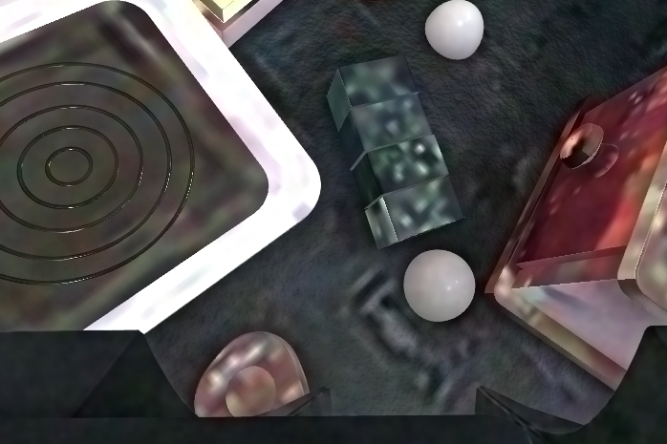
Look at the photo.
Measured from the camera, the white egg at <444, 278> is 8.8 inches away.
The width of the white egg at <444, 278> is 1.4 inches.
